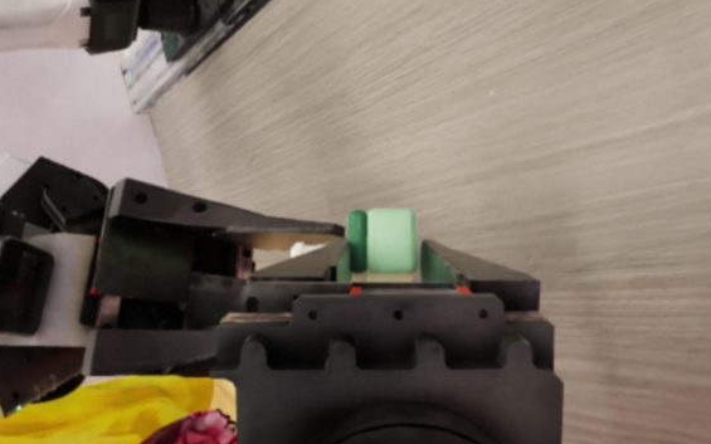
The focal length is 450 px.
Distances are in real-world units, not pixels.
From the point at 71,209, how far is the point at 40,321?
0.345 ft

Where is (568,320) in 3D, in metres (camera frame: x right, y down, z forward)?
(0.151, 0.069, 0.318)

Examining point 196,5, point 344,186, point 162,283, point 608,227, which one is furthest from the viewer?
point 196,5

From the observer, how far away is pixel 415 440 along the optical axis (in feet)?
0.28

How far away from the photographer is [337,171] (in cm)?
46.4

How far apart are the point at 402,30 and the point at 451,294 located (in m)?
0.32

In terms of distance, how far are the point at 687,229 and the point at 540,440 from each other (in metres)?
0.22

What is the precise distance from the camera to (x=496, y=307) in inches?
4.14

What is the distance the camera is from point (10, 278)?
20.3 cm

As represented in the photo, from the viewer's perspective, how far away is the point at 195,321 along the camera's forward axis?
0.27 m

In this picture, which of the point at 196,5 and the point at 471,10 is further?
the point at 196,5

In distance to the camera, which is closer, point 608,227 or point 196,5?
point 608,227

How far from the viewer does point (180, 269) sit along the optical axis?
10.46 inches

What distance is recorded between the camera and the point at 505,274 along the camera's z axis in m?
0.13

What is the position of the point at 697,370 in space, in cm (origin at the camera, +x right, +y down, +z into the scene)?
(20.4, 8.8, 26.6)

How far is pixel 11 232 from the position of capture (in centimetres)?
22.1

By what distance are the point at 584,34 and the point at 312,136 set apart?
0.918ft

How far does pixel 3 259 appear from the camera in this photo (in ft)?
0.65

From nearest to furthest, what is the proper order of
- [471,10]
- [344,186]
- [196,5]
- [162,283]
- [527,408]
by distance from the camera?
[527,408]
[162,283]
[471,10]
[344,186]
[196,5]

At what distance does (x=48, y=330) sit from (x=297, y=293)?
0.18 m

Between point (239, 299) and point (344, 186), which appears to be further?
point (344, 186)

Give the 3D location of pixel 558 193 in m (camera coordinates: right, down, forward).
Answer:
(0.138, -0.020, 0.305)

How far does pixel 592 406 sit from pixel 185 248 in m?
0.30
